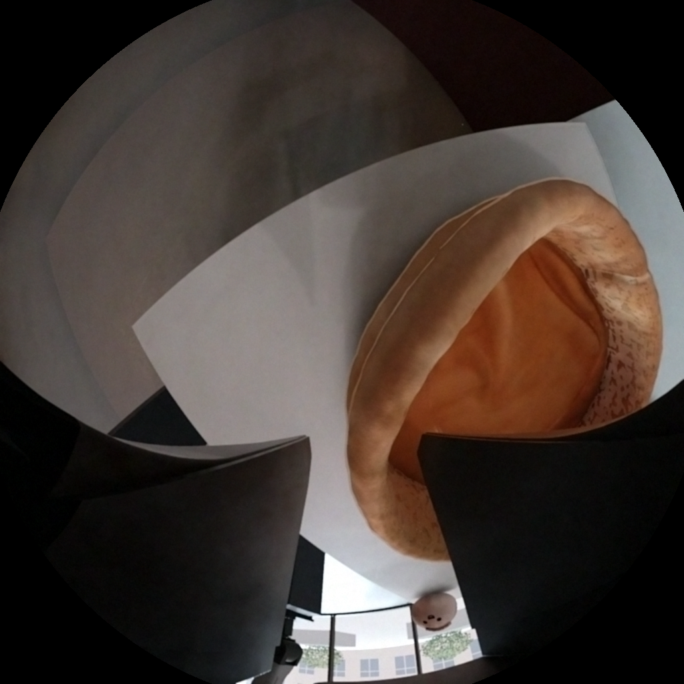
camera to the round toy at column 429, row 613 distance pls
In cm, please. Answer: The distance between the lens and the round toy at column 429, row 613 is 24.1 centimeters.
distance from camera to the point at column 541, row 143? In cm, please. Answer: The range from the camera to the point at column 541, row 143 is 9.2 centimeters.
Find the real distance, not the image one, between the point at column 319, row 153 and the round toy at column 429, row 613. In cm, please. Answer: From the point at column 319, row 153 to the round toy at column 429, row 613 it is 127.6 centimeters.
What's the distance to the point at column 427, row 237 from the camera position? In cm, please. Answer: Seen from the camera, the point at column 427, row 237 lies at a depth of 12.0 centimeters.
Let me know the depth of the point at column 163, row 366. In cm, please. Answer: From the lens, the point at column 163, row 366 is about 14.8 centimeters away.
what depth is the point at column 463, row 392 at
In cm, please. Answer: From the lens, the point at column 463, row 392 is about 14.2 centimeters away.
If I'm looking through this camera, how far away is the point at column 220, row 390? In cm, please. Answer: The distance between the camera and the point at column 220, row 390 comes out to 15.2 centimeters.
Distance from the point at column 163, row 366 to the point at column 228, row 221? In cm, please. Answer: As the crow flies, the point at column 228, row 221 to the point at column 163, row 366 is 85.3 centimeters.
